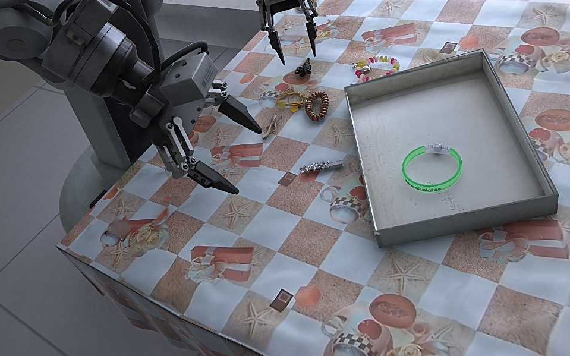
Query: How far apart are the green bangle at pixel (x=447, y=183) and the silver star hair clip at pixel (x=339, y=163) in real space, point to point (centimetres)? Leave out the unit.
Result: 16.3
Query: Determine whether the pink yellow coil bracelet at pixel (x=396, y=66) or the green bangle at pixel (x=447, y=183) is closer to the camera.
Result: green bangle
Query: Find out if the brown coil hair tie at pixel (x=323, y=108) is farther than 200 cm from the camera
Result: No
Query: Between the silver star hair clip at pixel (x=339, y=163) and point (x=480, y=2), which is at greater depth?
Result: point (x=480, y=2)
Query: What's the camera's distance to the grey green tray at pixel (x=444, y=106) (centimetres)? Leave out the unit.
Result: 82.0
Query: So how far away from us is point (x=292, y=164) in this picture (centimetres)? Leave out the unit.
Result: 83.8
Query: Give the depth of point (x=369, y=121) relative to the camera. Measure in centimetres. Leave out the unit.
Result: 84.7
